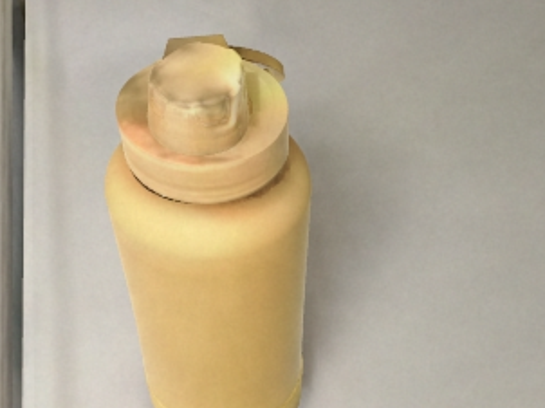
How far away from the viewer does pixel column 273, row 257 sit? About 0.324 m.
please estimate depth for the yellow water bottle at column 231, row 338 About 0.357 m.
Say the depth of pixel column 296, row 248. About 0.337 m.
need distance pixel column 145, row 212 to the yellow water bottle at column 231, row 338 About 0.083 m.
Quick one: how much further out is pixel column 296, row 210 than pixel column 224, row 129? About 0.043 m.
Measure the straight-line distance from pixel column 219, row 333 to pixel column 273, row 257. About 0.053 m.
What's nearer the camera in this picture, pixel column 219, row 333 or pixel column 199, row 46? Pixel column 199, row 46.
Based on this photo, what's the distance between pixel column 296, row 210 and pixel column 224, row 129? About 0.059 m.
